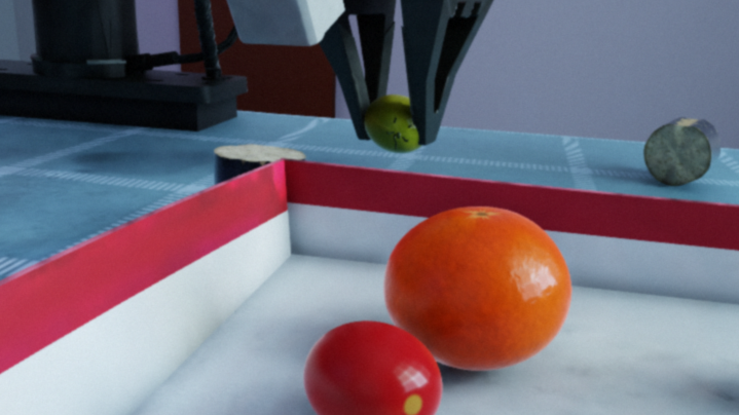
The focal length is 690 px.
Which object lies further away from the lens, the red cherry tomato at <356, 400> or the orange tangerine at <491, 272>? Reply in plain English.
Answer:
Looks like the orange tangerine.
Quick one: depth of the yellow-green tomato at <394, 130>? Round it. Reply in plain English.
Answer:
Roughly 32 centimetres from the viewpoint.
Tell me how far into the scene the spot at <393, 306> sits, measured from the camera. Round it. Reply in plain English.
Answer:
Maybe 15 centimetres.
What distance is there between the spot at <347, 264> and the red cherry tomato at <356, 400>? Round it. Reply in plain English.
Answer:
Around 11 centimetres, point to point.
Could you tell me how far apart the orange tangerine at <491, 272> and the yellow-green tomato at <394, 130> really are? Round it. Reply in plain English.
Answer:
It comes to 19 centimetres.
